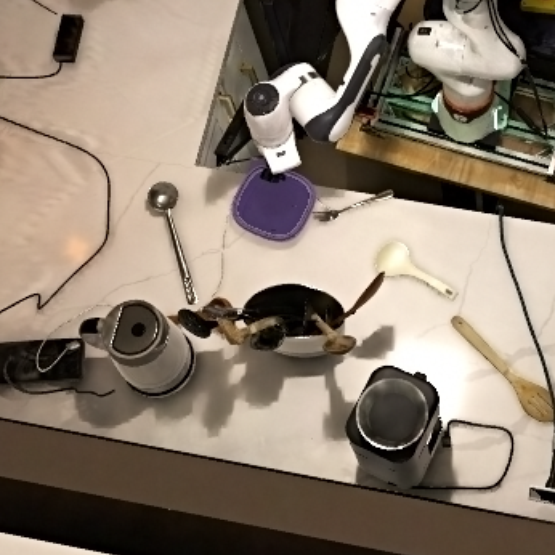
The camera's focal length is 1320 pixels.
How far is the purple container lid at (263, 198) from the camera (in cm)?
302.7
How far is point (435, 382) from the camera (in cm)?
277.2
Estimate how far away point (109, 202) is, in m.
2.982
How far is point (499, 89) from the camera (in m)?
3.130
